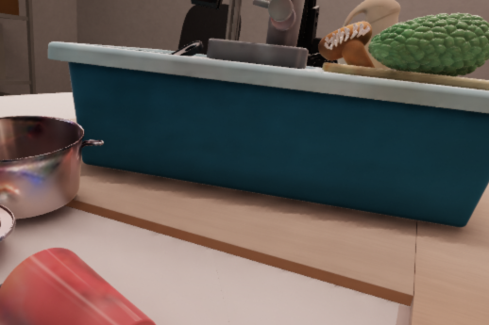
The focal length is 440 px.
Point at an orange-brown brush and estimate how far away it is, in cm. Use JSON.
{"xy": [357, 37], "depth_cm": 33.8}
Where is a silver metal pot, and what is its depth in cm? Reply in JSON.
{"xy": [25, 166], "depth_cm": 27.8}
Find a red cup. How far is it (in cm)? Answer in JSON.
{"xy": [78, 310], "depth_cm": 15.6}
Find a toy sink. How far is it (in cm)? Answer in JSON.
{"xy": [220, 130], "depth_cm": 37.5}
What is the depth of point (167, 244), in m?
0.29
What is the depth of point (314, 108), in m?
0.35
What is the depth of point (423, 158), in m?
0.34
